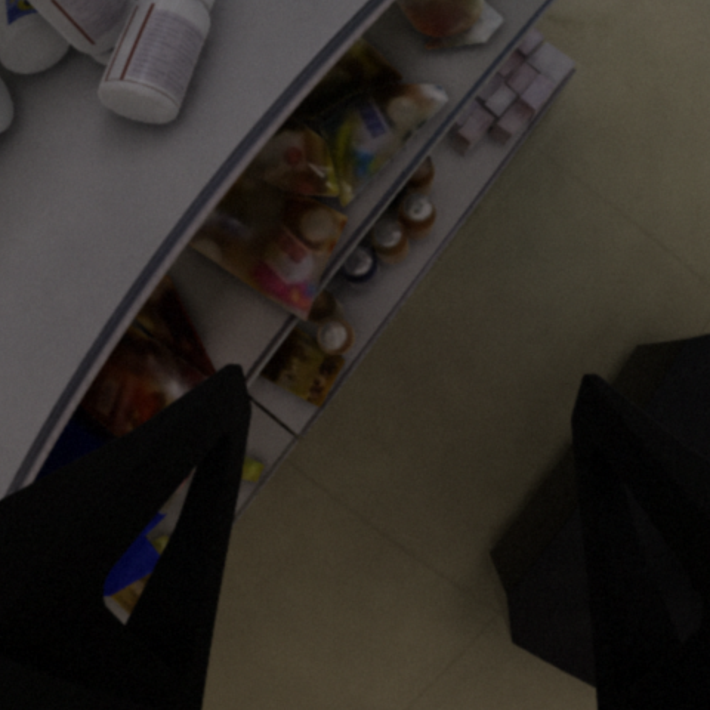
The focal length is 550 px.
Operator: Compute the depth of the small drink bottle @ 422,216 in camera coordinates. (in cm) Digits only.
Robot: 83.0
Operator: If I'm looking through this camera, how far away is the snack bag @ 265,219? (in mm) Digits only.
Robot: 590
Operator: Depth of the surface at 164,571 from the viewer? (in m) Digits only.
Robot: 0.096
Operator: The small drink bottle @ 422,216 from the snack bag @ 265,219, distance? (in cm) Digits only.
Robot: 32.1
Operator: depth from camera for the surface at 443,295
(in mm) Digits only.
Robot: 1036
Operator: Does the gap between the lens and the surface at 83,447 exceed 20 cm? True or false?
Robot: true
